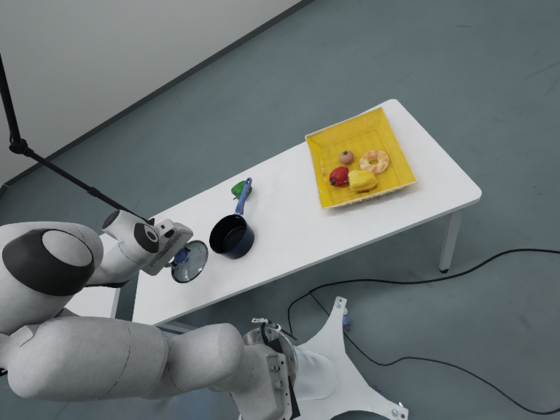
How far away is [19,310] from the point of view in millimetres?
320

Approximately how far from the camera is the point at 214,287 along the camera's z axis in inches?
41.01

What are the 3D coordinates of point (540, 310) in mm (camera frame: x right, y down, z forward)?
(1166, 448, 1180)

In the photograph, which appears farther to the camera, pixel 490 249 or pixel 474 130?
pixel 474 130

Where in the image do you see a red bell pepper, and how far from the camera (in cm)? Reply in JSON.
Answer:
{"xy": [340, 177], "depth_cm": 98.3}

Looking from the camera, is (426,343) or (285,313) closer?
(426,343)

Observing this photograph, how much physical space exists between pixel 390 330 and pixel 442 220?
0.705 meters

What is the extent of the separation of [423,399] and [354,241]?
0.884 m

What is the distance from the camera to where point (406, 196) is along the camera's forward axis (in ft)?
2.993

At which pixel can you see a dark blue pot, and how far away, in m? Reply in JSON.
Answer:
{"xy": [235, 242], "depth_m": 1.114}

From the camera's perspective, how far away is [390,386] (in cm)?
125.4

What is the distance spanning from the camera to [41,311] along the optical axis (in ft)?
1.110

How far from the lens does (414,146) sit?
1005 millimetres

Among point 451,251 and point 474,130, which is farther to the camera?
point 474,130

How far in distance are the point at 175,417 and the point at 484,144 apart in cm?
256.1

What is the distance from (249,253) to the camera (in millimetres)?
1061

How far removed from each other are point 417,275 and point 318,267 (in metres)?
0.573

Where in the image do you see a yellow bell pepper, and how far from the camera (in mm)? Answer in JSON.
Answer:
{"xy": [359, 178], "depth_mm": 933}

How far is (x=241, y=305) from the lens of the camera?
1798 mm

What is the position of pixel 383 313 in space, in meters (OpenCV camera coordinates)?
(0.558, 0.561, 1.426)

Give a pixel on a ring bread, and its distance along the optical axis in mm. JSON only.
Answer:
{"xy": [379, 168], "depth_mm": 981}
